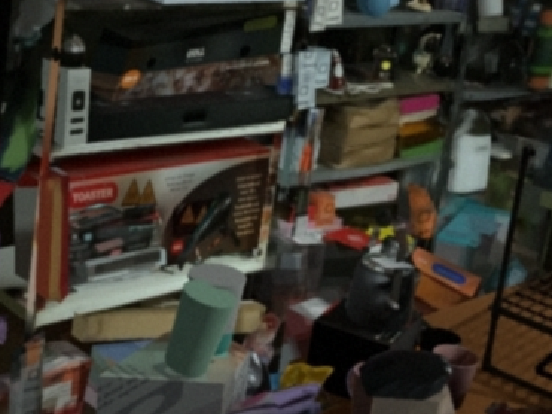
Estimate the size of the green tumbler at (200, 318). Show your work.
Physical size ≈ 14.8 cm
Edges: (182, 375), (212, 286)
Apparent size = √((212 - 182)² + (375 - 286)²) = 94 px
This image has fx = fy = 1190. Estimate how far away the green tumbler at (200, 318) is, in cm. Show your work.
Distance from the camera = focal length · physical size / apparent size = 1190 · 14.8 / 94 = 187.4 cm
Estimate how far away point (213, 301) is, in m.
1.90
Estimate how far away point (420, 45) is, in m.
4.04
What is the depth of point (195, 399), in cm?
192.5
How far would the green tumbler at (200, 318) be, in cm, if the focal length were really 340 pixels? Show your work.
Distance from the camera = focal length · physical size / apparent size = 340 · 14.8 / 94 = 53.5 cm
